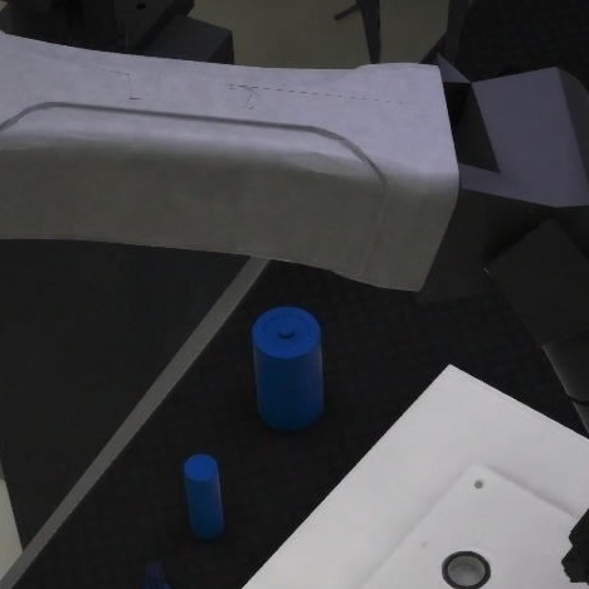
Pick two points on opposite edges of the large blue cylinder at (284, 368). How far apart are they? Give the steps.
True size ≈ 3.3 cm
Edges: (255, 370), (322, 367)
Size in pixels = √((322 − 255)² + (370 − 367)²) = 67 px
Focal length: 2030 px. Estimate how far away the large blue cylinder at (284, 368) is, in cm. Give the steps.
Depth = focal length × true size / size in pixels = 2030 × 3.3 / 67 = 100.0 cm
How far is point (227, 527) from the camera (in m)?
0.99
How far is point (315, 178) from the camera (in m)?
0.66
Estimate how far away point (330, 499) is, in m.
0.99
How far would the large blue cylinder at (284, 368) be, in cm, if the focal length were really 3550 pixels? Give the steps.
Depth = focal length × true size / size in pixels = 3550 × 3.3 / 67 = 174.9 cm
